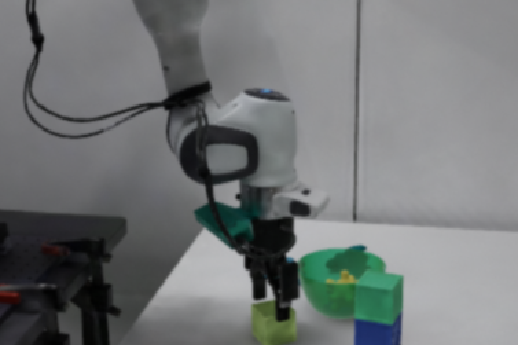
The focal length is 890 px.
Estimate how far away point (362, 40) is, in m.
1.77
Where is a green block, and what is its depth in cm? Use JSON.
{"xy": [385, 307], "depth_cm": 123.1}
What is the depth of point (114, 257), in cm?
206.6
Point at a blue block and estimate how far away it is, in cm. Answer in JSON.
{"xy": [385, 337], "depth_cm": 125.0}
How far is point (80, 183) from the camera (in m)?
2.01
